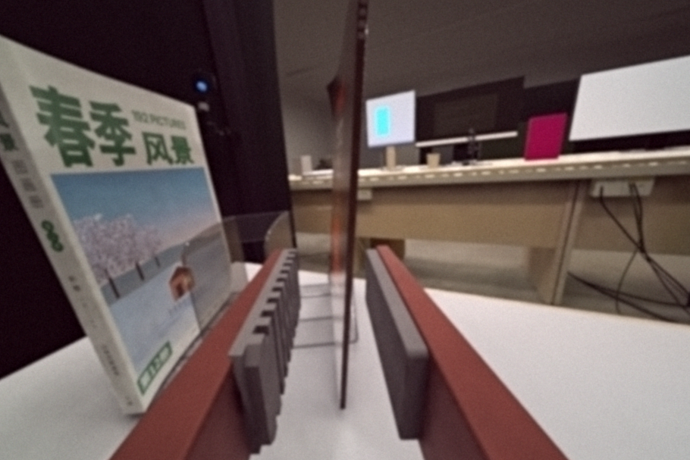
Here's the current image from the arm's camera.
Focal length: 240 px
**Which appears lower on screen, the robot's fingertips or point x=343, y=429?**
Point x=343, y=429

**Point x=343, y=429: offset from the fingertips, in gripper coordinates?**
Right 0.008 m, down 0.152 m, forward 0.054 m

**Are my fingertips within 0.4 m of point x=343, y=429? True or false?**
True

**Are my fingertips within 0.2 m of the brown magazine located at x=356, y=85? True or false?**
True

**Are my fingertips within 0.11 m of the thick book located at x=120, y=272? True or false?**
False

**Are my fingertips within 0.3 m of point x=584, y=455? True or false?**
True

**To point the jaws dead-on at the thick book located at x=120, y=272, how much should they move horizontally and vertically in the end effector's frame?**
Left 0.166 m, down 0.049 m

